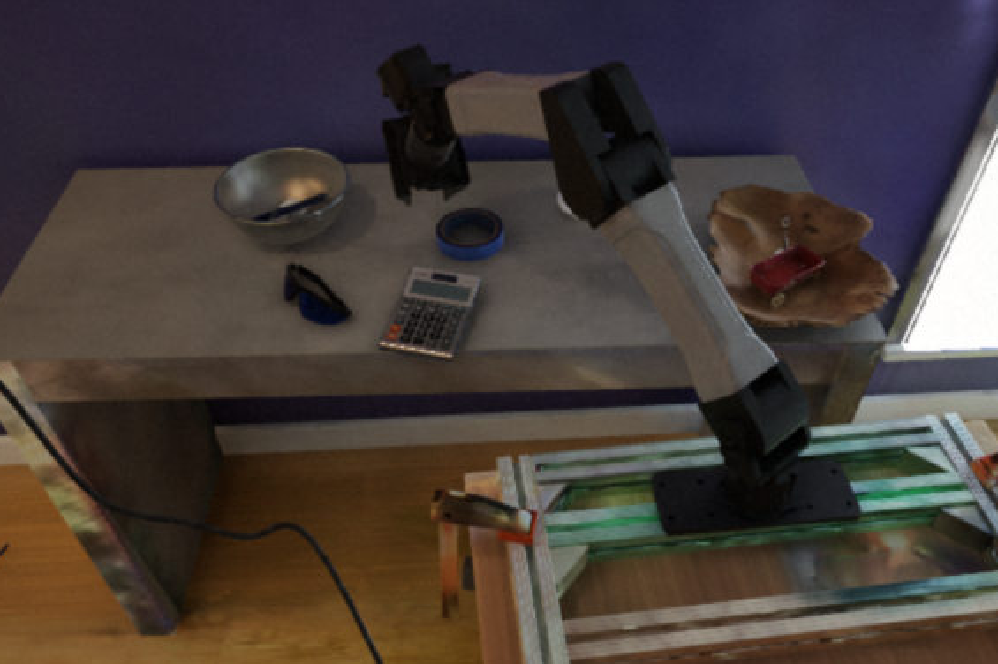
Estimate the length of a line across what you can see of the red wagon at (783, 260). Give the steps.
True span ≈ 9.1 cm
Edges: (752, 287), (803, 245)
Apparent span = √((803 − 752)² + (287 − 245)²) = 66 px
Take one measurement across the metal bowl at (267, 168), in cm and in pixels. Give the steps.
True span ≈ 19.1 cm
Edges: (214, 195), (344, 195)
Apparent span = 344 − 214 = 130 px
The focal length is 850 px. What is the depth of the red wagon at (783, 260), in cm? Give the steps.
Depth = focal length × true span ÷ apparent span = 850 × 9.1 ÷ 66 = 117.2 cm
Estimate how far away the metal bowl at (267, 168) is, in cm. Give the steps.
Depth = focal length × true span ÷ apparent span = 850 × 19.1 ÷ 130 = 124.9 cm
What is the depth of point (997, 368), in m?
1.886
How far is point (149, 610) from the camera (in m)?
1.547
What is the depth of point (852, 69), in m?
1.362
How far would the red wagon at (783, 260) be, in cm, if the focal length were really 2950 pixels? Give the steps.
Depth = focal length × true span ÷ apparent span = 2950 × 9.1 ÷ 66 = 406.7 cm
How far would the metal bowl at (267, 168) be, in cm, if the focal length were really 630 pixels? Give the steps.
Depth = focal length × true span ÷ apparent span = 630 × 19.1 ÷ 130 = 92.6 cm
